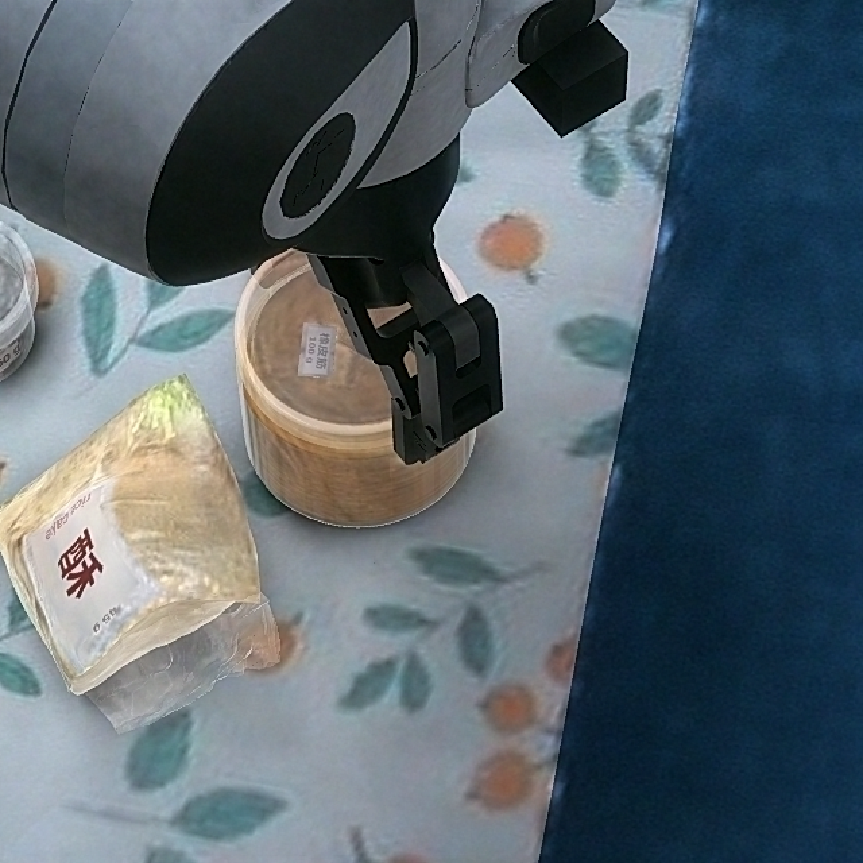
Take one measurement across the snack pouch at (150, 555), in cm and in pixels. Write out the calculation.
Real size ~ 8.6 cm
Opposite edges: (27, 614), (245, 510)
Size in pixels = sqrt((245 - 27)**2 + (614 - 510)**2) = 242 px
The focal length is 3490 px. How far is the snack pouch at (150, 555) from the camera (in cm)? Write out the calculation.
Depth = focal length * real size / size in pixels = 3490 * 8.6 / 242 = 124.0 cm
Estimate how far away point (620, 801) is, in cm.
118.0
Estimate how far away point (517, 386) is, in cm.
126.1
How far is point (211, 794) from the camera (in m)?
1.18
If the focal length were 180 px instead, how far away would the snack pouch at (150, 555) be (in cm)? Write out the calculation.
Depth = focal length * real size / size in pixels = 180 * 8.6 / 242 = 6.4 cm
